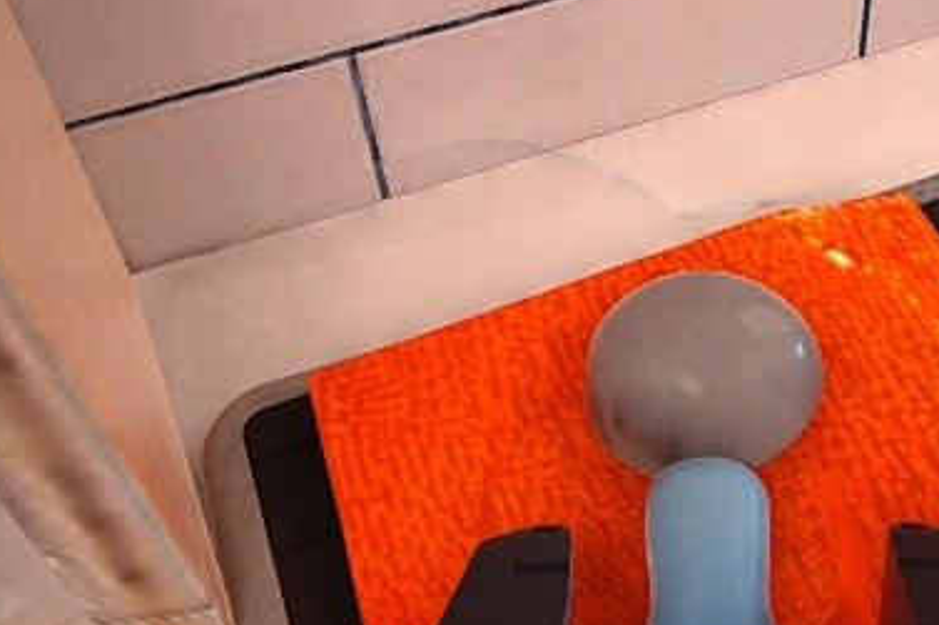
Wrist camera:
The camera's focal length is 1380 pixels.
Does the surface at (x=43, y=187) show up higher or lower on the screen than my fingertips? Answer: Higher
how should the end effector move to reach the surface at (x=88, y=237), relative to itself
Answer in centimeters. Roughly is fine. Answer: Left 9 cm, up 3 cm and forward 4 cm
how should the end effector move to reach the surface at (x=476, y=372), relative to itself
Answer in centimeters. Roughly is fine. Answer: Left 4 cm, up 0 cm and forward 5 cm
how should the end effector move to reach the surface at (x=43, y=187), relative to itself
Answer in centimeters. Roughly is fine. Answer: Left 8 cm, up 5 cm and forward 2 cm
